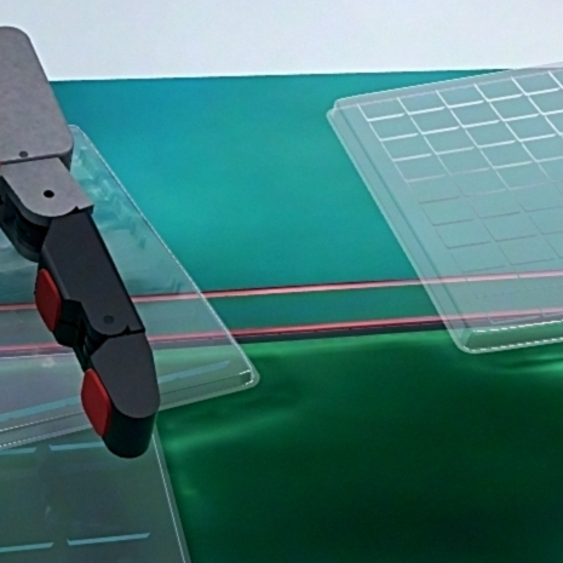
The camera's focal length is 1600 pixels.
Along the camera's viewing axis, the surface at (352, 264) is 107.6 centimeters out.
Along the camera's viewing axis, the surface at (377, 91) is 122.1 centimeters out.
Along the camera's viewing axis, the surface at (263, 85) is 120.9 centimeters out.
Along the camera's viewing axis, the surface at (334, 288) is 104.5 centimeters out.
